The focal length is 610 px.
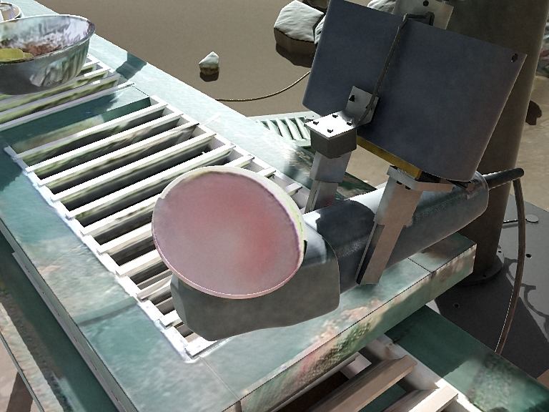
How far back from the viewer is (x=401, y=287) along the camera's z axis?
524 millimetres

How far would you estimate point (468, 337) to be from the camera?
0.53m

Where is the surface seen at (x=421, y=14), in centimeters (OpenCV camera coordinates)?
(9.3, -12.1, 38.7)

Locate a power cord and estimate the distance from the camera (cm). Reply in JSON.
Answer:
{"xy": [522, 247], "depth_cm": 60.0}

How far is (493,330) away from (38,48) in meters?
0.92

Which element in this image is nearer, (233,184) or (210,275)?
(210,275)

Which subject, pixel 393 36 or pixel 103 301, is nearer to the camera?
pixel 393 36

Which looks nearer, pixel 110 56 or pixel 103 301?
pixel 103 301

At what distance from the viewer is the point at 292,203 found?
0.39 m

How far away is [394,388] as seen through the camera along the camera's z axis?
21.44 inches

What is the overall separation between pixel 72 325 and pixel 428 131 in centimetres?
34.5

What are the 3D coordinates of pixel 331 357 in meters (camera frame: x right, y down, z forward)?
(0.046, 0.121, 0.491)

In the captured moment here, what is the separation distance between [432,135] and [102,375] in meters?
0.33

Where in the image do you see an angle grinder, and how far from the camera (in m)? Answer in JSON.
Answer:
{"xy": [271, 263], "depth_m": 0.362}

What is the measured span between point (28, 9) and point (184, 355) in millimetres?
1091

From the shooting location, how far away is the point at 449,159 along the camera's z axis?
0.37 m

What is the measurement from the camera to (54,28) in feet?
3.36

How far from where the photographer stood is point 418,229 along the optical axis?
464 millimetres

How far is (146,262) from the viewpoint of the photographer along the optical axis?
57.2 centimetres
